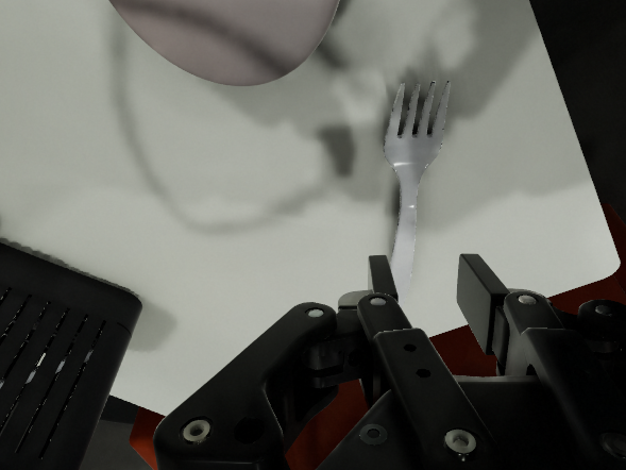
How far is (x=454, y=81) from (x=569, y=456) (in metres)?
0.14

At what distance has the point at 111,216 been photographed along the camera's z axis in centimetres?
22.9

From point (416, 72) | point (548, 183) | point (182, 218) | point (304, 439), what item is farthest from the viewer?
point (304, 439)

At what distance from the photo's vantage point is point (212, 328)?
0.981ft

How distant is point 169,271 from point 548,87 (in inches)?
8.65

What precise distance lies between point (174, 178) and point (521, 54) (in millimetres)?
162

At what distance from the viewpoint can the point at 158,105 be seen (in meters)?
0.18

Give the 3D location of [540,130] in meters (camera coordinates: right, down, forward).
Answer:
(0.101, -0.047, 0.186)

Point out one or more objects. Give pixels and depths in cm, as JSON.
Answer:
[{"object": "fork", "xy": [400, 156], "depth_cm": 19.5}]

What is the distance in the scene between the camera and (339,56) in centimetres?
16.6

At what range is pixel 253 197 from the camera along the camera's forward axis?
0.712 ft

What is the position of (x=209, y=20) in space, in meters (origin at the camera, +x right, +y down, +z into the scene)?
(-0.029, -0.061, 0.121)

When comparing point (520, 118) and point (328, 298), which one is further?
point (328, 298)

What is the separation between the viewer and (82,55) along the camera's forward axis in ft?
0.56

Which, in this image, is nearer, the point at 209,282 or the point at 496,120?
the point at 496,120

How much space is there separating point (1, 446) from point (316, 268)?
17.0 centimetres

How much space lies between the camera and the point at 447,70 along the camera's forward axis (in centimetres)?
16.9

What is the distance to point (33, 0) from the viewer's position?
0.513 ft
